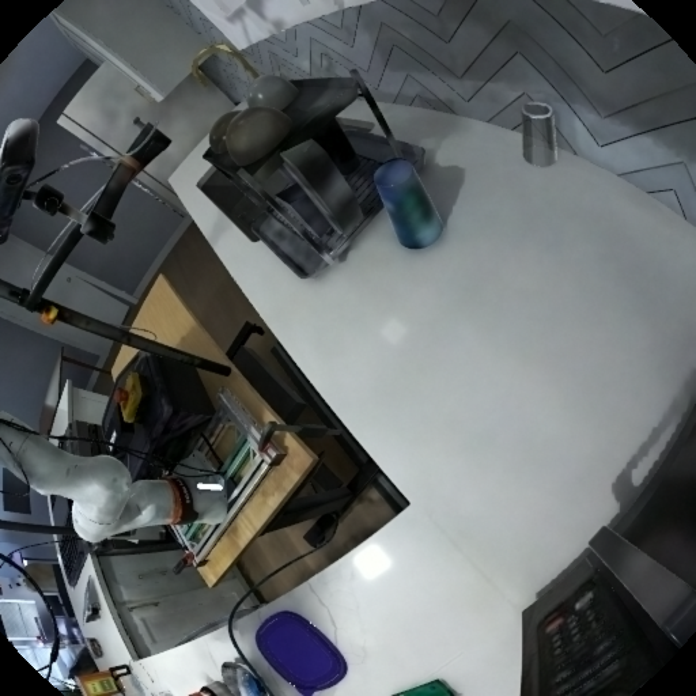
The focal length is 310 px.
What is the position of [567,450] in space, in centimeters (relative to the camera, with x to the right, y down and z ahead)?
(26.8, 12.5, 29.6)

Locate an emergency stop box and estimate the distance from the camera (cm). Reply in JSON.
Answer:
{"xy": [132, 396], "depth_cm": 65.6}

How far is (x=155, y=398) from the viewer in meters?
0.69

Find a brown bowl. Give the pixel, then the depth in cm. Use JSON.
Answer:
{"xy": [254, 131], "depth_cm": 34.7}

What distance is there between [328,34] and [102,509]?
1187 millimetres

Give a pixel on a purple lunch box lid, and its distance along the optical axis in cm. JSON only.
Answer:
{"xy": [302, 651], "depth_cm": 34.3}

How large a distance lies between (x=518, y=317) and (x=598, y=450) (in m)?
0.21

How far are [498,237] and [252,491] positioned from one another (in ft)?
2.48

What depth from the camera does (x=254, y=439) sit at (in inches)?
28.36

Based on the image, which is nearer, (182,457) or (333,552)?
(182,457)

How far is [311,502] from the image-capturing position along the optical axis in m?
0.94

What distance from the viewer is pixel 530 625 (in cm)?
18.6

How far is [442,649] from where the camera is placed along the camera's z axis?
268 millimetres

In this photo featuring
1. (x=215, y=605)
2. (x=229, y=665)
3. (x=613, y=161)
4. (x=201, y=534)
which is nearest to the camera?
(x=613, y=161)

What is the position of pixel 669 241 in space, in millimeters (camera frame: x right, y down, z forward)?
(502, -167, 272)

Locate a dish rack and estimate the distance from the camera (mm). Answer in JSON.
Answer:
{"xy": [307, 237], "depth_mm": 462}

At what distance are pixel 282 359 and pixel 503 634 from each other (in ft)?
5.41

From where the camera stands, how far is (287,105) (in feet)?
1.36

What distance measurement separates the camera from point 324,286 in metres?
0.55

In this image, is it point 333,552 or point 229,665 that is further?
point 333,552

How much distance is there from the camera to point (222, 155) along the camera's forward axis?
0.47 m
